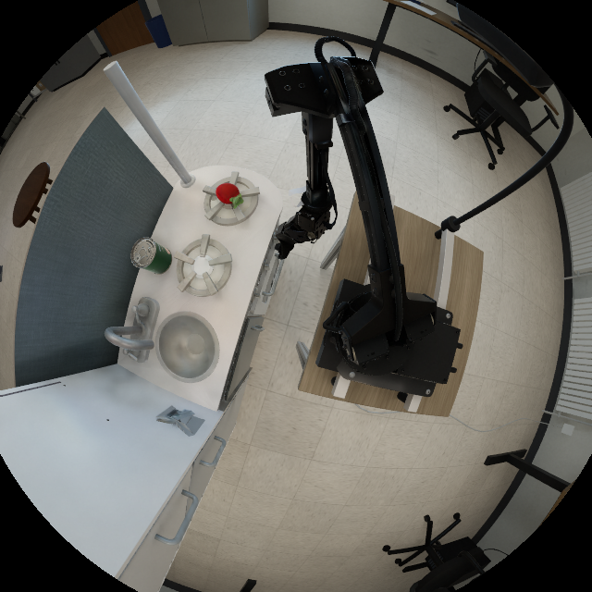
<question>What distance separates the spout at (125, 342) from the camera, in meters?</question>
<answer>I'd say 0.312 m.</answer>
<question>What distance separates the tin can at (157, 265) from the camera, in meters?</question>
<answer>I'd say 0.432 m.</answer>
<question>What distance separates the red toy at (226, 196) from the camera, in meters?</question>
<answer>I'd say 0.446 m.</answer>
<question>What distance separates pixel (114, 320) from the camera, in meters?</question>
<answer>I'd say 0.446 m.</answer>
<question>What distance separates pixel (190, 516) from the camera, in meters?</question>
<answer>I'd say 0.184 m.</answer>
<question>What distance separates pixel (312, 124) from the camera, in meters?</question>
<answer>I'd say 0.188 m.</answer>
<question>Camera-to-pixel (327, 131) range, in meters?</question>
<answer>That's 0.201 m.</answer>
